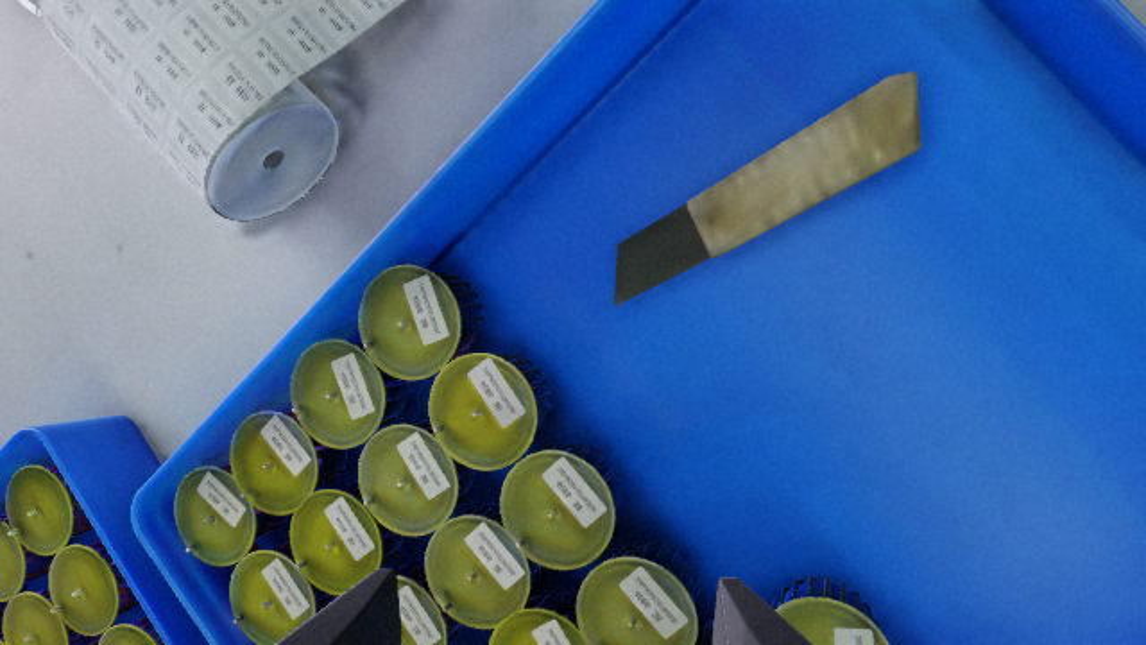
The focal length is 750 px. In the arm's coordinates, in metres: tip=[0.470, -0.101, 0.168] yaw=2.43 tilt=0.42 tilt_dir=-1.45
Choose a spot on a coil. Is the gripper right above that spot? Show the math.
Coil: at (480, 418)
Spot straight below the gripper: (696, 425)
Offset right in the image ≈ -0.060 m
Offset up in the image ≈ 0.002 m
Image right, in the arm's axes = (cos(yaw), sin(yaw)) = (cos(2.43), sin(2.43)) = (-0.757, 0.653)
Image up, in the arm's axes = (-sin(yaw), cos(yaw)) = (-0.653, -0.757)
Move = offset right · image right + offset up · image up = -0.060 · (-0.757, 0.653) + 0.002 · (-0.653, -0.757) = (0.044, -0.041) m
New position = tip + move = (0.470, -0.101) + (0.044, -0.041) = (0.514, -0.142) m
Length of the move = √(0.044² + (-0.041)²) = 0.060 m
Lined up (within 0.02 m)? 0.060 ≥ 0.02, so no
